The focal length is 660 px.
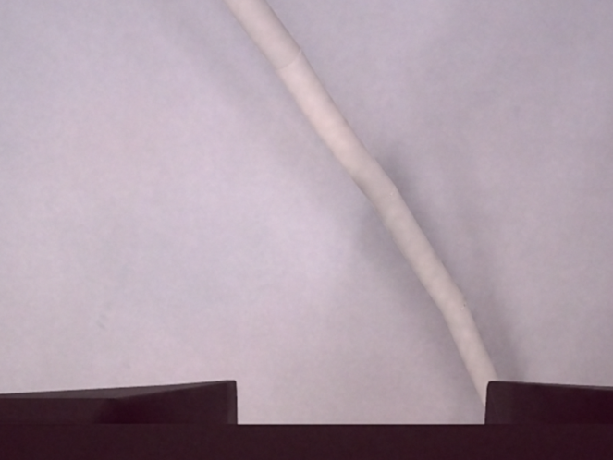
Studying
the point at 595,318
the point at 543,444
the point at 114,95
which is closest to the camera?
the point at 543,444

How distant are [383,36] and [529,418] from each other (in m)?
0.106

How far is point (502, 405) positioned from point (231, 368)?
110 millimetres

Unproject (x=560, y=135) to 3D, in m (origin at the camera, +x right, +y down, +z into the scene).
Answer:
(0.070, -0.026, 0.181)

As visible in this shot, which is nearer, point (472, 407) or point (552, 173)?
point (552, 173)

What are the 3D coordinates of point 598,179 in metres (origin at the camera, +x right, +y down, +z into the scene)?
(0.082, -0.014, 0.186)

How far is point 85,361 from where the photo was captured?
0.693 ft

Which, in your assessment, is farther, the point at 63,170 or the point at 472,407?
the point at 472,407

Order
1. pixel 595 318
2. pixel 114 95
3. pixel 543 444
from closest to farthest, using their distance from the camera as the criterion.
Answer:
pixel 543 444 < pixel 114 95 < pixel 595 318

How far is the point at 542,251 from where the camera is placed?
19.4 centimetres

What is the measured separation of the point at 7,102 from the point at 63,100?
0.051 feet

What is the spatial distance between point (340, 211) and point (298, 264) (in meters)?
0.021

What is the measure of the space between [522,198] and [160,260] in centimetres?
10.8

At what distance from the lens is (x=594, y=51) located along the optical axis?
6.81 inches

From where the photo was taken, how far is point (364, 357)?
209 millimetres

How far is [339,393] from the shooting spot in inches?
8.42

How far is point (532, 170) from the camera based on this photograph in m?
0.185

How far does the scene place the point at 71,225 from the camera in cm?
19.4

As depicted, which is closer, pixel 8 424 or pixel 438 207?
pixel 8 424

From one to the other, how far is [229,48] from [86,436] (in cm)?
13.8

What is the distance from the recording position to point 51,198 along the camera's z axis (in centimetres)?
19.1

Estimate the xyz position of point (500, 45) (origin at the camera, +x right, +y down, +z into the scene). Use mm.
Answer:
(51, -48, 173)

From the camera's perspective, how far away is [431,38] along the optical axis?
172mm
